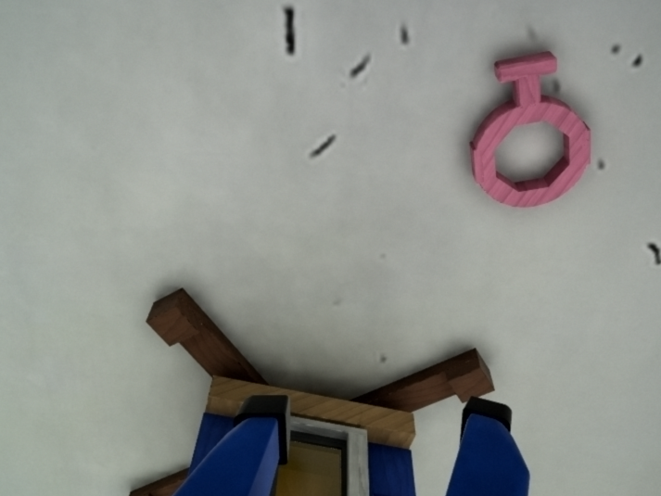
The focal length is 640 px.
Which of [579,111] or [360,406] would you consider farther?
[360,406]

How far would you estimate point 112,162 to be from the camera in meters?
0.213

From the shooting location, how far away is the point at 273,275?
0.775ft

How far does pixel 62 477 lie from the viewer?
0.301m

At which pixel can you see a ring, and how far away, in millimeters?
[500, 188], 207 millimeters

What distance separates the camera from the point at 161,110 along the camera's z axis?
20.3 cm

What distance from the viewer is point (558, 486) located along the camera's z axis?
0.297m

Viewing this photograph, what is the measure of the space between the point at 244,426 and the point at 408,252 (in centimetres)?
9.9

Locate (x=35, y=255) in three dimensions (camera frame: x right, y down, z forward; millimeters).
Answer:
(-106, 3, 234)

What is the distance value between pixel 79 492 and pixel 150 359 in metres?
0.096

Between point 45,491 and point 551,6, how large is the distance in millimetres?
296

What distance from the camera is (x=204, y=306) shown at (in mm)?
245

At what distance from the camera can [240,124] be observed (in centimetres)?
20.5

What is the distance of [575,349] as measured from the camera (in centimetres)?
25.2

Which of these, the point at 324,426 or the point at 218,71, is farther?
the point at 324,426

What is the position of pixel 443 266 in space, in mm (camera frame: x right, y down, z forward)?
(41, 7, 232)

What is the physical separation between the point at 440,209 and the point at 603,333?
3.39 inches
